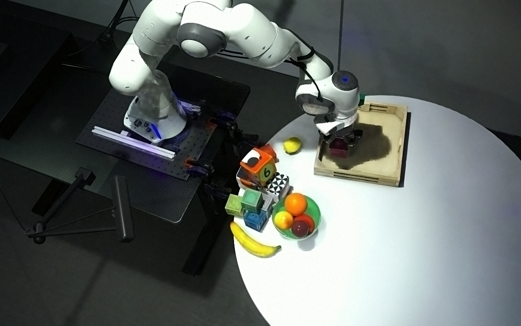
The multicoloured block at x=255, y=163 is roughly 0.11 metres across.
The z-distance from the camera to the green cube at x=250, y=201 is 1.66 metres.
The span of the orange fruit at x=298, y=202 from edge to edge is 0.07 metres.
